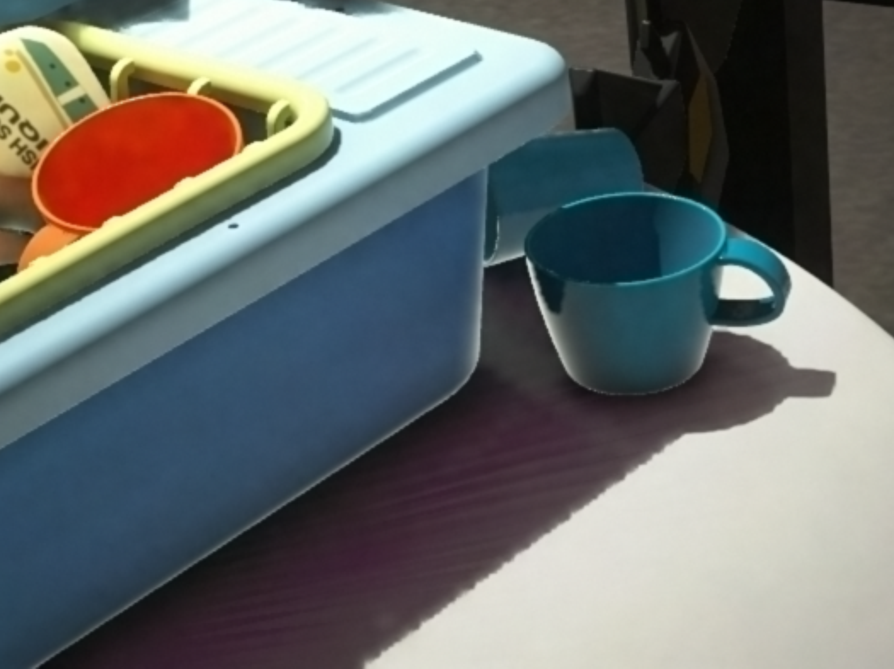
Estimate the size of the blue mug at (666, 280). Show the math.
True span ≈ 6.6 cm
Edges: (545, 321), (766, 247)
Span in the image = √((766 - 545)² + (321 - 247)²) = 233 px
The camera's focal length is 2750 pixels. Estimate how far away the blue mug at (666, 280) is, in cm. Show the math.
Depth = focal length · true span / span in the image = 2750 · 6.6 / 233 = 77.9 cm
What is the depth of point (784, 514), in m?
0.73
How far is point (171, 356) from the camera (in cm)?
68.9
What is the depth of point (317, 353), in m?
0.73
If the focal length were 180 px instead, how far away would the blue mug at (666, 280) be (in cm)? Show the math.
Depth = focal length · true span / span in the image = 180 · 6.6 / 233 = 5.1 cm
